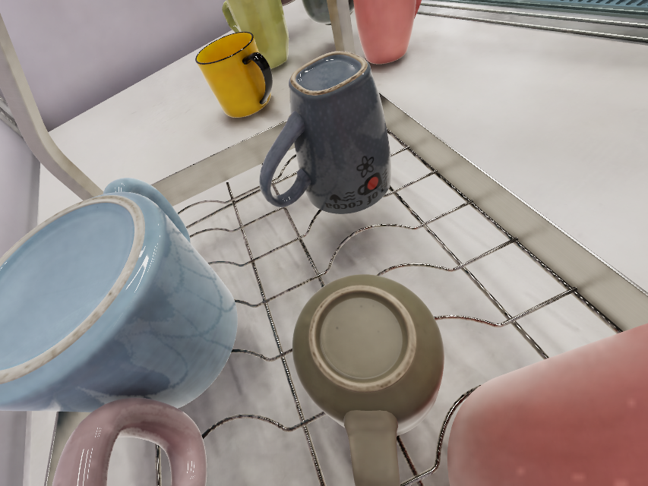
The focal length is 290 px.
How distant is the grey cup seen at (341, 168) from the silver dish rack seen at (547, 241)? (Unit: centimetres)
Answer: 12.0 cm
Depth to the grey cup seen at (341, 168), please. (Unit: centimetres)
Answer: 18.7 cm
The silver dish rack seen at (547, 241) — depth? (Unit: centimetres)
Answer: 16.5 cm
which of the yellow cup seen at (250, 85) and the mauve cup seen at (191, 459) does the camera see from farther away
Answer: the yellow cup
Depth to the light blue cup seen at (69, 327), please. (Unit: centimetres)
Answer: 10.1 cm
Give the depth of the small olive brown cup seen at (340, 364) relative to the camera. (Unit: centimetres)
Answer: 11.0 cm
